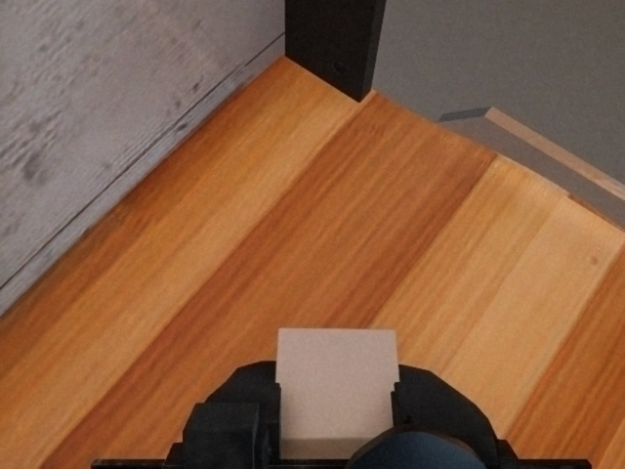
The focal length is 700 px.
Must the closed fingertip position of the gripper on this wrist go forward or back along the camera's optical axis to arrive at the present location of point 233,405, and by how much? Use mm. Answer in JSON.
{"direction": "back", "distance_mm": 40}

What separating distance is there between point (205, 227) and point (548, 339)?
13.7 centimetres

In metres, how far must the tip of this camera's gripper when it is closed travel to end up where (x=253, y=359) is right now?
0.08

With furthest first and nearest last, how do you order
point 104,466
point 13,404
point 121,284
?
1. point 121,284
2. point 13,404
3. point 104,466

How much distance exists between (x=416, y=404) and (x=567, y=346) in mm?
133

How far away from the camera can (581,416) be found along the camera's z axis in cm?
25.0

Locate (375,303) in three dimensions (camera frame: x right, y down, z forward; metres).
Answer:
(0.024, 0.026, 0.265)

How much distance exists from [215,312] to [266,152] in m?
0.07

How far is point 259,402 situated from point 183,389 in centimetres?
10.5

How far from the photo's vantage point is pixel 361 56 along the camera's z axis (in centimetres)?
27.8

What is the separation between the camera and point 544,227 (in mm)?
281

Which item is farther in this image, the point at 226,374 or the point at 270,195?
the point at 270,195

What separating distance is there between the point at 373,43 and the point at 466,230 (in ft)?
0.27

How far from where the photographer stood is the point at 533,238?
0.916 feet

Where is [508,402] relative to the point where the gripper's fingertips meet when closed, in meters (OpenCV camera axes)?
(0.064, 0.015, 0.070)

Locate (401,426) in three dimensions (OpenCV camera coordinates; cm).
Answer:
(1.6, 3.4, 12.3)

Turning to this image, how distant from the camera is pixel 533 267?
0.898ft

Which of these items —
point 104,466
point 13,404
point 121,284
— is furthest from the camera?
point 121,284

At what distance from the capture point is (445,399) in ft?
0.50

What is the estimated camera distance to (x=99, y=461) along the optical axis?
0.14m

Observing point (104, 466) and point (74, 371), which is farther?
point (74, 371)

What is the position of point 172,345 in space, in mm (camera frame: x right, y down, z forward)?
(-51, 40, 256)

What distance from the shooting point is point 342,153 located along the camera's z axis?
0.962ft

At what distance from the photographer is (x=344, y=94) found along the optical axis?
30.6 cm

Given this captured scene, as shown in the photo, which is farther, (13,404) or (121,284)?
(121,284)

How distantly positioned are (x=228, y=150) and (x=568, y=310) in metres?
0.15

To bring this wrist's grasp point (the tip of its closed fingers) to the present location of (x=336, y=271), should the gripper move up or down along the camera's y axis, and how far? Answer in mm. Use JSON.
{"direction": "up", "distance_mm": 30}
